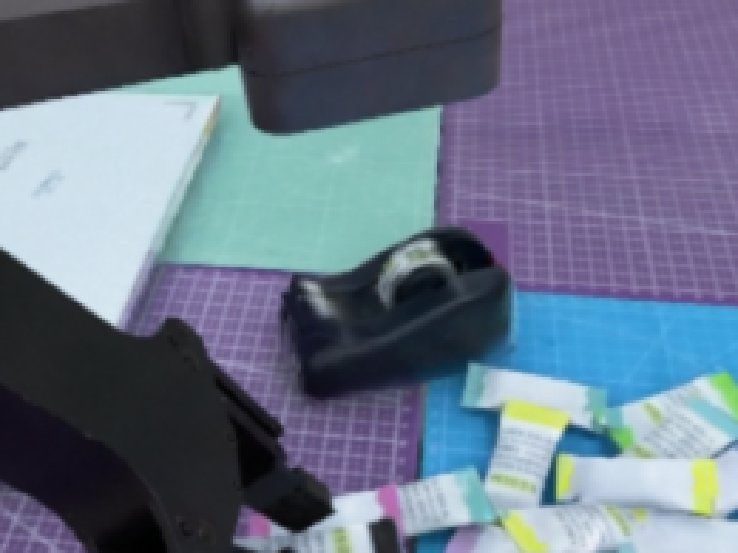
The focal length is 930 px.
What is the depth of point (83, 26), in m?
0.141
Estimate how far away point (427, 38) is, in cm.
14.0
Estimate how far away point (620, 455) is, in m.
0.375
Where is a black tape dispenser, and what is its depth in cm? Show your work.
Position in the image: (373, 338)
Edge pixels: (283, 354), (510, 279)
Span in pixels = sqrt((510 - 283)**2 + (354 - 279)**2) = 239 px
Actual span ~ 10.4 cm
Depth = focal length * actual span / span in pixels = 930 * 10.4 / 239 = 40.5 cm
